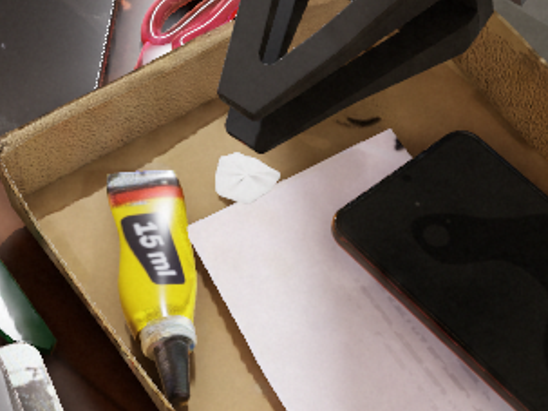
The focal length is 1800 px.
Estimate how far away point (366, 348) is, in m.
0.639
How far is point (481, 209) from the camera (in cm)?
67.3
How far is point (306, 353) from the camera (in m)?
0.635
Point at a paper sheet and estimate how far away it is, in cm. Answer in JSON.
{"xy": [286, 263], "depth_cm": 65.8}
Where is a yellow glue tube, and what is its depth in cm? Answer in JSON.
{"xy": [138, 218], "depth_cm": 66.1}
